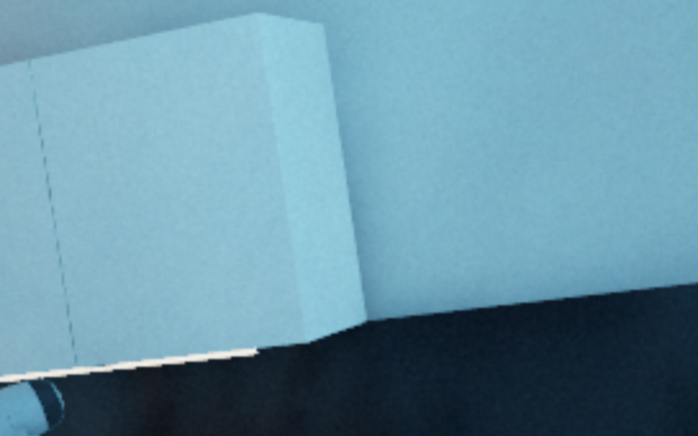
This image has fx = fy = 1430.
Between the surface at (660, 193) and the surface at (50, 157), what's the distance? No need to be exact. Reply in plain English.
Answer: Looks like 1.3 m.
Can you measure the surface at (3, 196) to the surface at (204, 221)? No need to be exact. Reply in plain English.
Answer: About 0.5 m.
Is the surface at (347, 427) less than 2.5 m from the camera? Return a boolean.
Answer: False
Quick check: how far is the surface at (347, 427) from the surface at (355, 260)? No need to be exact. Reply in plain English.
Answer: It comes to 0.4 m.
Please report the distance between the lens and the surface at (204, 221). No need to be exact. Reply in plain English.
Answer: Depth: 3.1 m.
From this vantage point, how far off is the surface at (355, 260)? No need to be exact. Reply in plain English.
Answer: Its depth is about 3.3 m.
What distance is the surface at (309, 311) from the camera at? No need to be exact. Reply in plain English.
Answer: The surface at (309, 311) sits about 3.0 m away.
